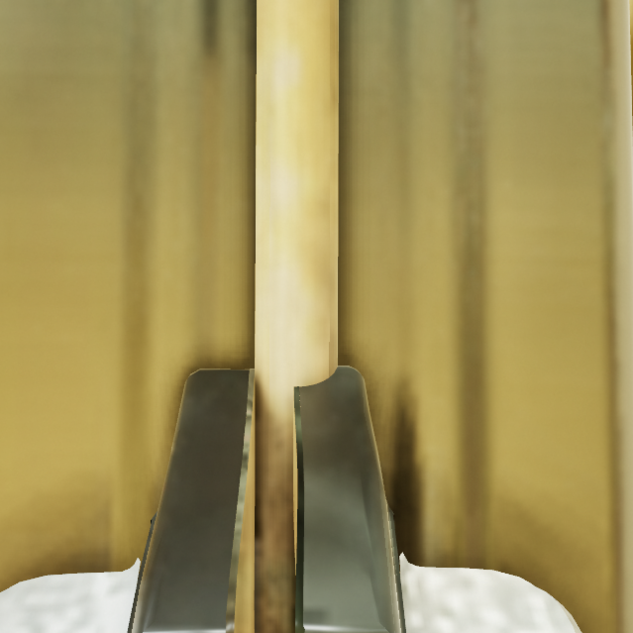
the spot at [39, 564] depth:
93 millimeters
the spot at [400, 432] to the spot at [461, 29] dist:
44 millimeters
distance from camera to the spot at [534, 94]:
99 millimeters
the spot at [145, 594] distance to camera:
59 millimeters
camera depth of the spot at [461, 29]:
99 millimeters
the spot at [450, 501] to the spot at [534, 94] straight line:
45 millimeters
